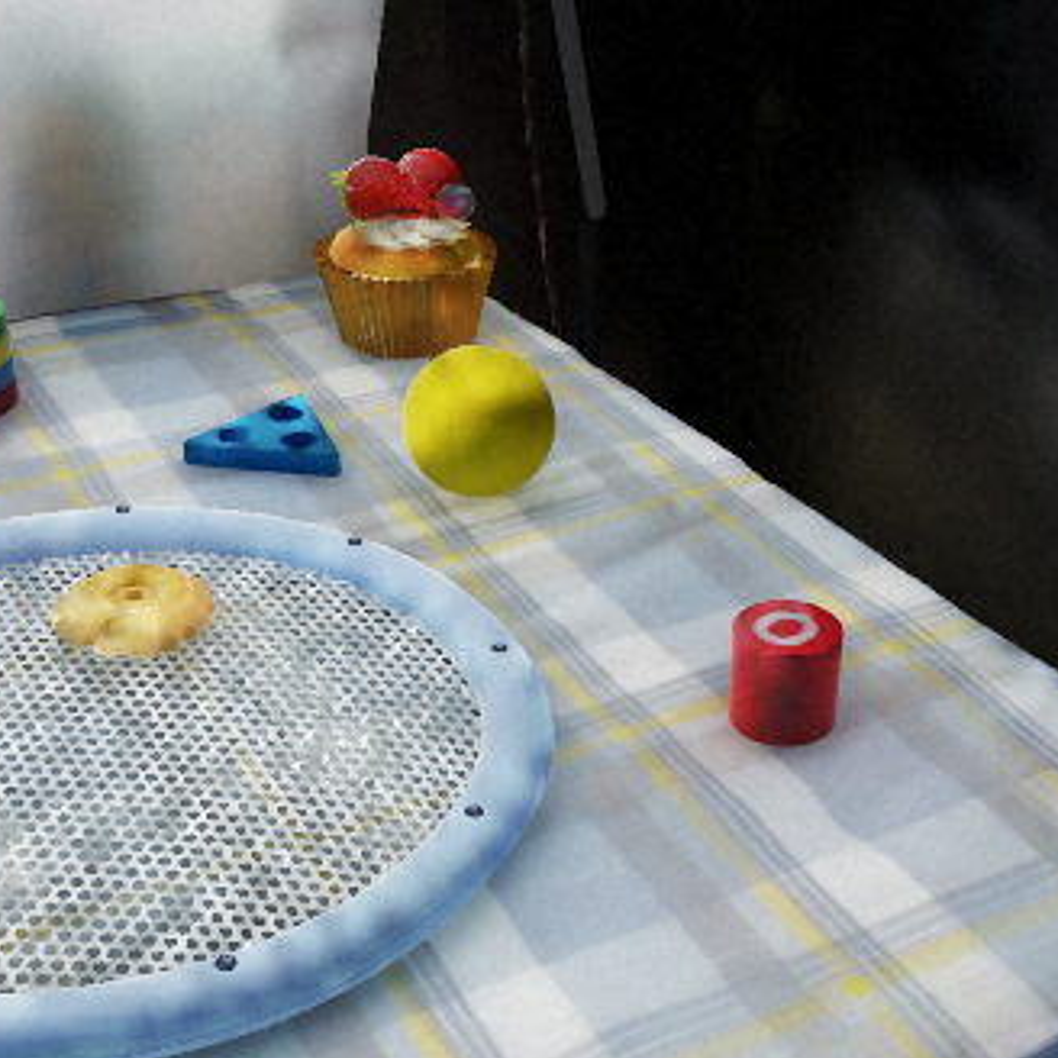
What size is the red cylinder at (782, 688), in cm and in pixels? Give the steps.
Real size ~ 4.0 cm
Edge pixels: (778, 748), (790, 600)
Size in pixels = sqrt((790 - 778)**2 + (748 - 600)**2) = 148 px
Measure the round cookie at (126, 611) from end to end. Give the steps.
Real size ~ 4.2 cm
Edge pixels: (55, 611), (216, 611)
Size in pixels = 216 - 55 = 161 px
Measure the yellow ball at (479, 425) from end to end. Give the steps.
Real size ~ 4.8 cm
Edge pixels: (479, 345), (479, 495)
Size in pixels = 495 - 345 = 150 px
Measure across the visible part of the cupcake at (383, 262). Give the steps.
Real size ~ 6.3 cm
Edge pixels: (323, 284), (476, 230)
Size in pixels = sqrt((476 - 323)**2 + (284 - 230)**2) = 162 px
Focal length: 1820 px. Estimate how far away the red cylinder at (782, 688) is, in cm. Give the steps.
Distance from the camera = focal length * real size / size in pixels = 1820 * 4.0 / 148 = 49.2 cm
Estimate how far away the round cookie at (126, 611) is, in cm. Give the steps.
Distance from the camera = focal length * real size / size in pixels = 1820 * 4.2 / 161 = 47.5 cm
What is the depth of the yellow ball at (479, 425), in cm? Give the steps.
Distance from the camera = focal length * real size / size in pixels = 1820 * 4.8 / 150 = 58.2 cm
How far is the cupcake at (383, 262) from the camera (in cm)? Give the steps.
Distance from the camera = focal length * real size / size in pixels = 1820 * 6.3 / 162 = 70.8 cm
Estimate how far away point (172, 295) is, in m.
0.74
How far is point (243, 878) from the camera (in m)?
0.41
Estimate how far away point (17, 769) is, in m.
0.46
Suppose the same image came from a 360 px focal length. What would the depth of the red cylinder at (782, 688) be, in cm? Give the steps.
Distance from the camera = focal length * real size / size in pixels = 360 * 4.0 / 148 = 9.7 cm
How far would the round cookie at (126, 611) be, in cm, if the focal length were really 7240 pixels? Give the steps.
Distance from the camera = focal length * real size / size in pixels = 7240 * 4.2 / 161 = 188.9 cm
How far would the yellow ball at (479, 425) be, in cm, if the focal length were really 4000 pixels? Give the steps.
Distance from the camera = focal length * real size / size in pixels = 4000 * 4.8 / 150 = 128.0 cm
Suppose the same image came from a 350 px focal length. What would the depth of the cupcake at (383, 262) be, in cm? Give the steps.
Distance from the camera = focal length * real size / size in pixels = 350 * 6.3 / 162 = 13.6 cm
